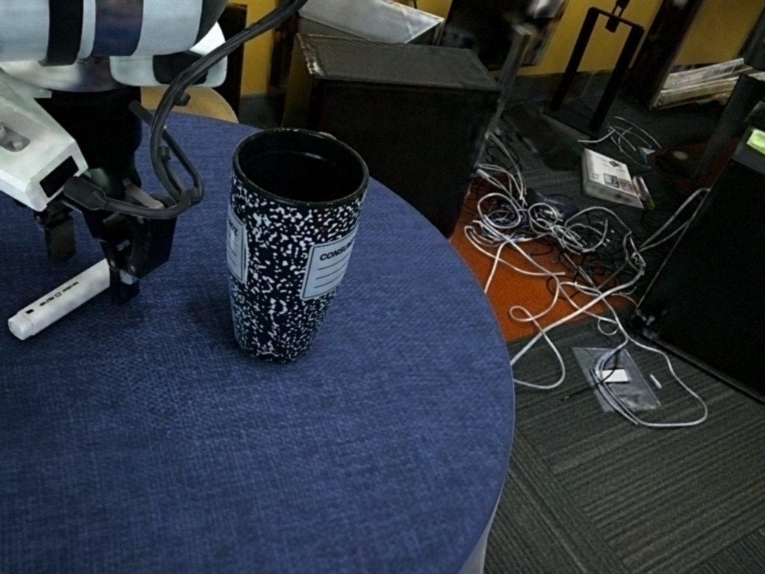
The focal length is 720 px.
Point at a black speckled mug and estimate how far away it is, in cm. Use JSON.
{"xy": [282, 271], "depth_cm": 46.1}
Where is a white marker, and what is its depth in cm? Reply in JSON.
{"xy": [72, 300], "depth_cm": 52.5}
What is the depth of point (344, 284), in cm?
62.0
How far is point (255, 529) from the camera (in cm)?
43.8
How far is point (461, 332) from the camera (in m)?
0.606
